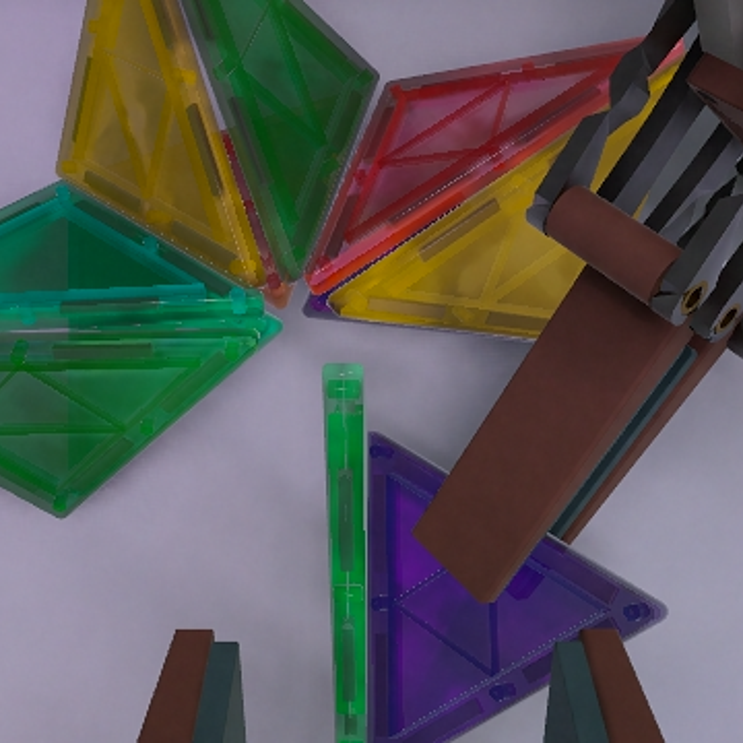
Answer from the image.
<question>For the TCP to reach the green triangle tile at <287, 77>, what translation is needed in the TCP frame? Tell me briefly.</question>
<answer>Approximately 0.02 m to the left, 0.04 m up and 0.15 m forward.</answer>
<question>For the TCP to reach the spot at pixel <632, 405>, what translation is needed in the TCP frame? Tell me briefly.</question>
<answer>Approximately 0.04 m to the right, 0.00 m up and 0.07 m forward.</answer>
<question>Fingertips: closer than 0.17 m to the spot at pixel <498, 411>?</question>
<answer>Yes.</answer>
